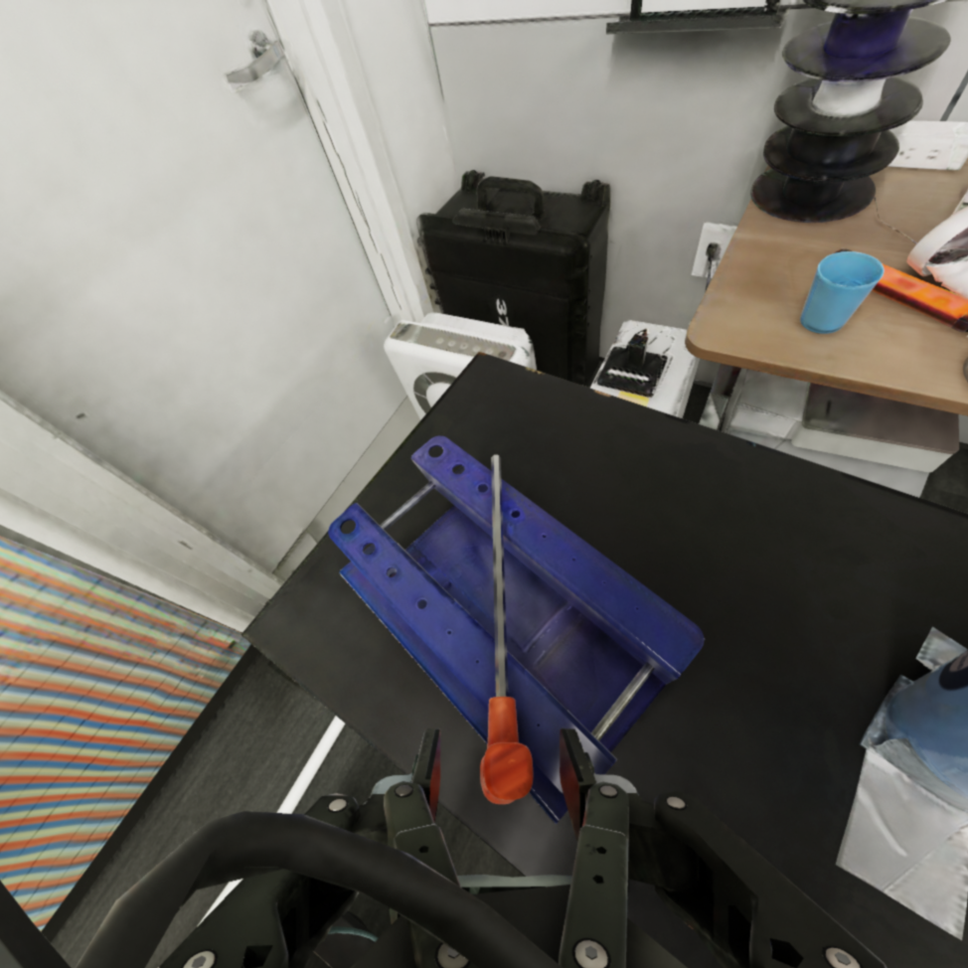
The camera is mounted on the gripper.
fingertip distance (pixel (20, 928)) = 32.4cm
pixel (843, 726) distance along gripper axis = 6.3cm
pixel (843, 726) L/R of the fingertips = right
hand lateral shift for pixel (299, 619) = left 13.9cm
gripper advance to level with pixel (299, 619) = 15.2cm
required vertical fingertip shift to pixel (299, 619), wrist frame = up 1.3cm
